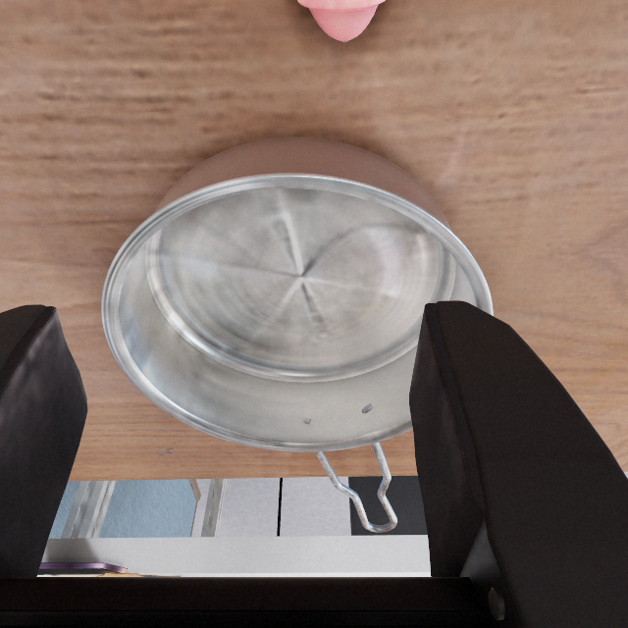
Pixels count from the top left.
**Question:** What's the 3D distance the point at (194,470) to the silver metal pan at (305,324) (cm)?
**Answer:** about 10.2 cm

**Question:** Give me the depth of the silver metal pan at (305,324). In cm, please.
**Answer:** about 18.4 cm

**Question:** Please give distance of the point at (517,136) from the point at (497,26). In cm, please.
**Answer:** about 2.7 cm

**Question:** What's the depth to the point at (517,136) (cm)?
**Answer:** about 14.0 cm

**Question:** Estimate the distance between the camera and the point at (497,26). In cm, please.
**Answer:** about 12.3 cm

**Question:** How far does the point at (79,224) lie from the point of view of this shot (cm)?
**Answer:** about 16.0 cm

